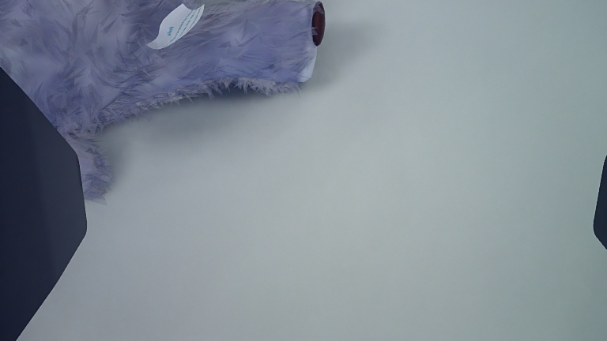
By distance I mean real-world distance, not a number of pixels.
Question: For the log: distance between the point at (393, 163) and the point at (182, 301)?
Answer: 117 mm

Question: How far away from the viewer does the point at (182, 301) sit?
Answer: 323 mm

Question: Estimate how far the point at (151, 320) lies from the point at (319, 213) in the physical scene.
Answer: 90 mm

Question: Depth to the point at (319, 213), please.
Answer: 334 mm

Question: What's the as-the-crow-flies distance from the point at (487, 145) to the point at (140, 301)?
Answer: 178 mm

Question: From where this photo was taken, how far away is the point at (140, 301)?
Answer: 324 mm

